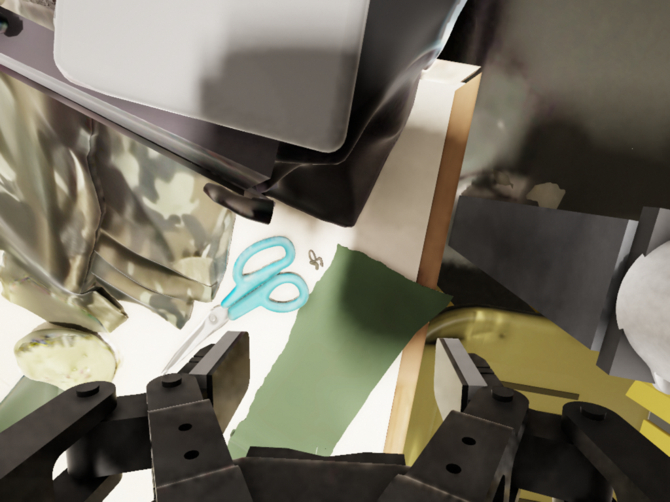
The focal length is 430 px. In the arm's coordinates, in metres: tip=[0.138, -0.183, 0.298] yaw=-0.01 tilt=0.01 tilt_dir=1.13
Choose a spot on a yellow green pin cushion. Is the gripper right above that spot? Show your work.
Yellow green pin cushion: pixel (63, 365)
Where the gripper would land: (353, 242)
Error right in the picture ≈ -0.299 m
Error up in the picture ≈ -0.133 m
Picture right, in the arm's axes = (cos(yaw), sin(yaw)) = (cos(-0.01), sin(-0.01)) = (1.000, -0.010)
Picture up, in the arm's axes = (-sin(yaw), cos(yaw)) = (0.010, 1.000)
Move = error right · picture right + error up · picture up = -0.299 · (1.000, -0.010) + (-0.133) · (0.010, 1.000) = (-0.300, -0.130) m
Goal = tip + move = (0.138, -0.183) + (-0.300, -0.130) = (-0.162, -0.313) m
Length of the move = √((-0.300)² + (-0.130)²) = 0.327 m
Lined up (within 0.02 m)? 0.327 ≥ 0.02, so no
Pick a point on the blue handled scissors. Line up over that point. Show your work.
Blue handled scissors: pixel (247, 285)
Where the gripper would land: (353, 242)
Error right in the picture ≈ -0.110 m
Error up in the picture ≈ -0.047 m
Picture right, in the arm's axes = (cos(yaw), sin(yaw)) = (cos(-0.01), sin(-0.01)) = (1.000, -0.010)
Picture up, in the arm's axes = (-sin(yaw), cos(yaw)) = (0.010, 1.000)
Move = error right · picture right + error up · picture up = -0.110 · (1.000, -0.010) + (-0.047) · (0.010, 1.000) = (-0.110, -0.046) m
Goal = tip + move = (0.138, -0.183) + (-0.110, -0.046) = (0.028, -0.229) m
Length of the move = √((-0.110)² + (-0.046)²) = 0.119 m
Already lined up (within 0.02 m)? 0.119 ≥ 0.02, so no
